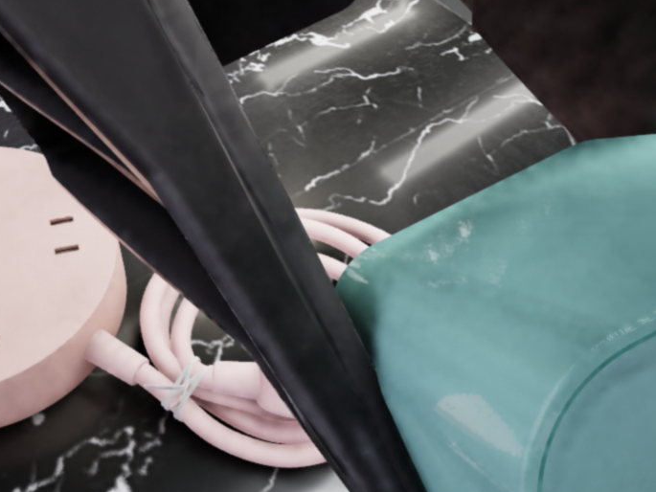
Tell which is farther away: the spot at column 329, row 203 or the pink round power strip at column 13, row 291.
spot at column 329, row 203
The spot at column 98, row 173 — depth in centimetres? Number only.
9.9
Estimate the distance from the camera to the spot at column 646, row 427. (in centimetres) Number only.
3.5
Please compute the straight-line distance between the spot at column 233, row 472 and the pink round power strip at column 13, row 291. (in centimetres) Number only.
9.0
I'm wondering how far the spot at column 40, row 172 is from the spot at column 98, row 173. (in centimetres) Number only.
15.2
